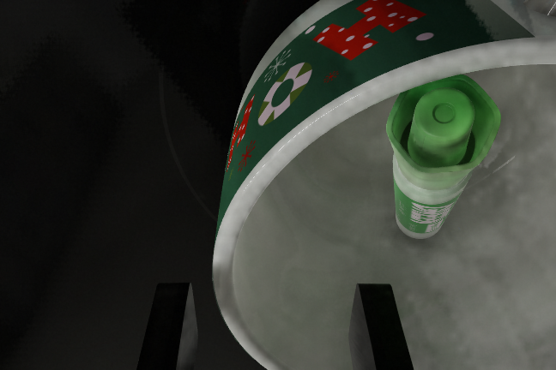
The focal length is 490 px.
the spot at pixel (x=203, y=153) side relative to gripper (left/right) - left
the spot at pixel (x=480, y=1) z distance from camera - 4 in
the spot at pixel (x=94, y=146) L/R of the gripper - left
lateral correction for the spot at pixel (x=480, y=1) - right
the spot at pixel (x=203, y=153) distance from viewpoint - 8 in
